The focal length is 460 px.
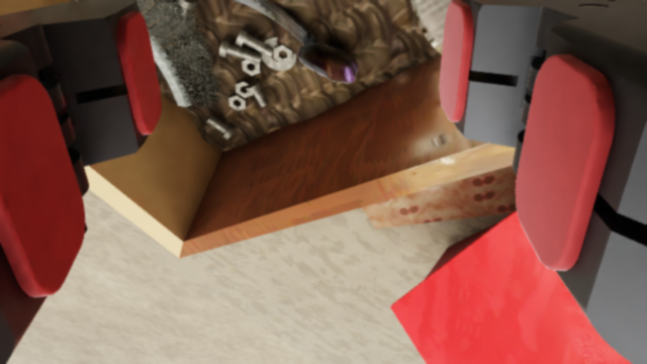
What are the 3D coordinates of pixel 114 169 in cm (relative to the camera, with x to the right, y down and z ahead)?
(-12.3, -0.7, 27.2)

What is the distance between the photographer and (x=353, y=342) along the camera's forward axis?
23.79 inches

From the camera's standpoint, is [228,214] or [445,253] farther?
[445,253]

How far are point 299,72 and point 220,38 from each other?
2.05 inches

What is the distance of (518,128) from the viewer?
12.9 cm

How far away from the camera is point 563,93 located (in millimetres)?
74

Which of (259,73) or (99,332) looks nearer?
(259,73)

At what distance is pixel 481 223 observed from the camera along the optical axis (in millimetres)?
397

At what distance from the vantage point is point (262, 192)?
28.6 centimetres

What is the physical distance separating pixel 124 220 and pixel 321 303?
0.778 ft

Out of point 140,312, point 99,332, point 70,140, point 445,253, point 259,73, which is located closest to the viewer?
point 70,140

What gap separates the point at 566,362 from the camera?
265mm

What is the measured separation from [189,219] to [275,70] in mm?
115

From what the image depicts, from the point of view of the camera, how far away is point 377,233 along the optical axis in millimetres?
428

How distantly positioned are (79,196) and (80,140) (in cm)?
3.9

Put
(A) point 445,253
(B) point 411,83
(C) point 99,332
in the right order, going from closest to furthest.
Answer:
(B) point 411,83 < (A) point 445,253 < (C) point 99,332

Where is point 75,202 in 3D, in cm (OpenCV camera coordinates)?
(-4.8, 0.4, 9.0)

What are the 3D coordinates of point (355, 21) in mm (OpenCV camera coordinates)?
(18, -91, 263)

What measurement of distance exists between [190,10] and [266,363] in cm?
57.7

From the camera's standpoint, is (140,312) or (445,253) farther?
(140,312)

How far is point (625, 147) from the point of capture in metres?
0.06

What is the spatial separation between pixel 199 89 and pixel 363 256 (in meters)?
0.25

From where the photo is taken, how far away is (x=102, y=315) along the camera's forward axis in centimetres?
66.6
